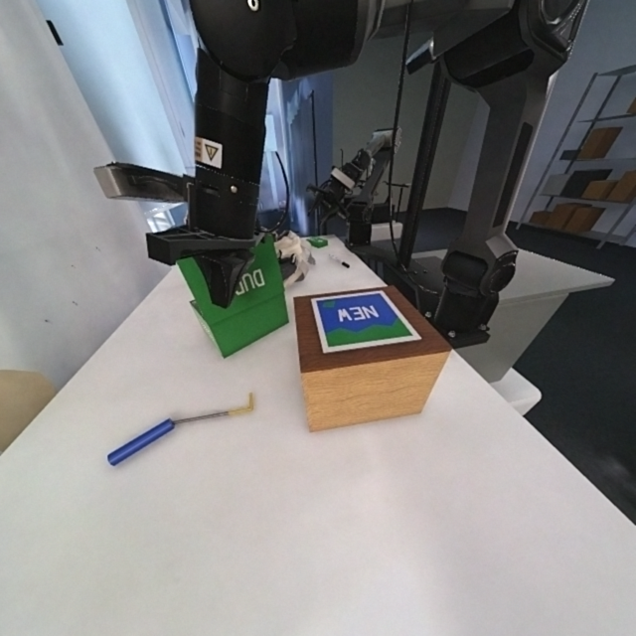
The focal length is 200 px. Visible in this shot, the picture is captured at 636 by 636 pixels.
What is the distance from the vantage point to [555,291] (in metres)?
0.605

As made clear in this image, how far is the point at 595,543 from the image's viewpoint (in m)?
0.201

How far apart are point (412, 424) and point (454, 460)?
0.058 m

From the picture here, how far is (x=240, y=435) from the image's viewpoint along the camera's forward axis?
0.297 m

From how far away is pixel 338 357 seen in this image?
0.732ft

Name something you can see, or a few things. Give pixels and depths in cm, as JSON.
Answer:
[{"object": "flat rectangular panel", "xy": [332, 317], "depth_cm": 27.6}]

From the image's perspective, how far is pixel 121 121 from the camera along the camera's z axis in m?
1.212

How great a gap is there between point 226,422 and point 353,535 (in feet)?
0.702

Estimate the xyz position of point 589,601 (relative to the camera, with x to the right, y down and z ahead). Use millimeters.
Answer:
(232, 243, 175)

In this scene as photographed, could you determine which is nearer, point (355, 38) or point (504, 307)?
point (355, 38)

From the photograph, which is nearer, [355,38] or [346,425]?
[355,38]

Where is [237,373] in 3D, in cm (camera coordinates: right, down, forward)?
(-15.4, 10.5, 38.9)

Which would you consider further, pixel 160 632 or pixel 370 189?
pixel 370 189

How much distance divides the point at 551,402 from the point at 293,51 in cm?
168.0

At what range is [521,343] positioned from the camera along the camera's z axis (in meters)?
0.757

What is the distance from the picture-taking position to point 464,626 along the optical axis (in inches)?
6.63

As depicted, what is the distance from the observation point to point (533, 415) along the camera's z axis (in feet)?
3.375

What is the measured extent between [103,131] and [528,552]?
1.972 metres
